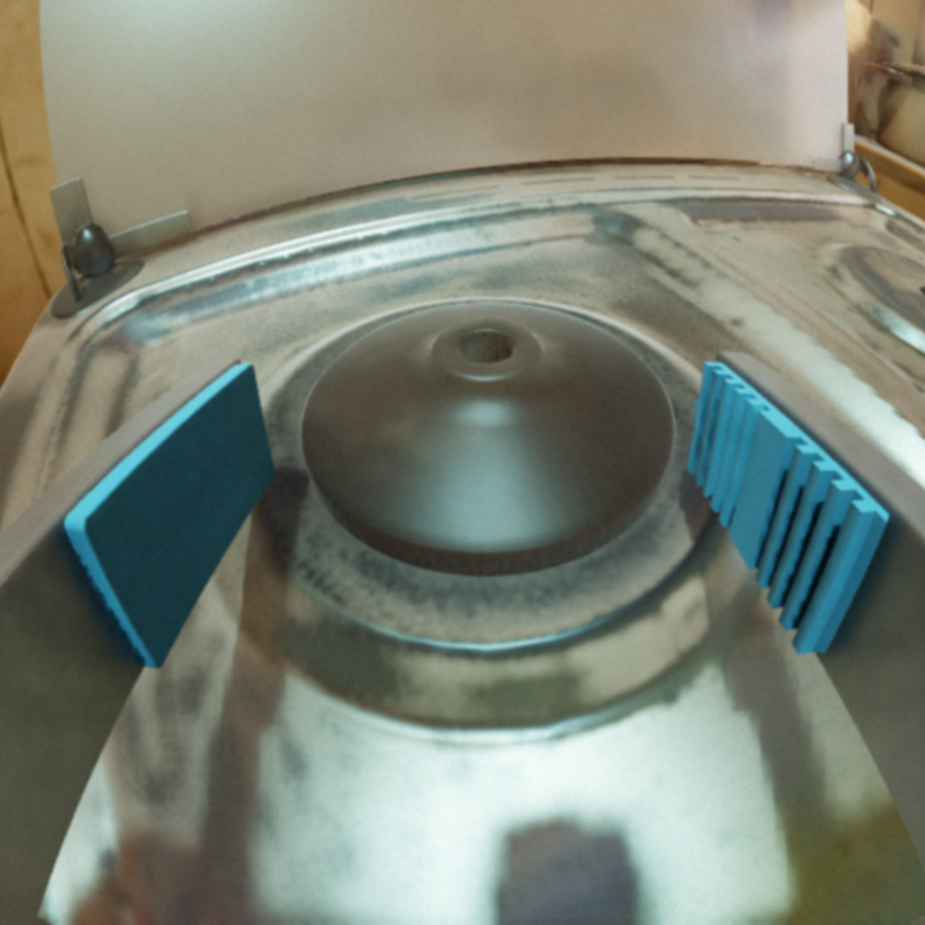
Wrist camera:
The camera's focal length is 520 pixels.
The distance from the gripper fingertips to the dark burner cap @ (456, 423) is what? Tell me briefly.
Around 0.8 cm, I'd say.
you're the gripper. is the point at (771, 127) less than 16 cm from your fingertips?
No
Do you know how far the fingertips are from the point at (283, 60)? Tell me briefly.
That's about 19.8 cm.
Gripper needs to face the point at (391, 63). What's the shift across and up/down? Tell me briefly.
Jog 4.1 cm to the left and 10.2 cm up.
tcp to the point at (391, 63) along the approach axis, how far
Tell me briefly.
16.3 cm forward.
